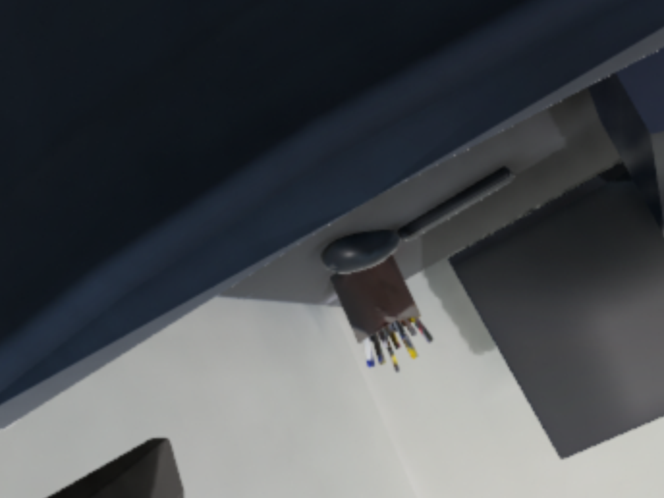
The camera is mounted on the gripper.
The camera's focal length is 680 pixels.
Can you tell how far point (215, 219) is from the camera?
Answer:
280 mm
Say the depth of point (271, 338).
Answer:
1017 mm
Straight-line distance, point (454, 292) to the long dark bar at (423, 222)?
Answer:
284 mm
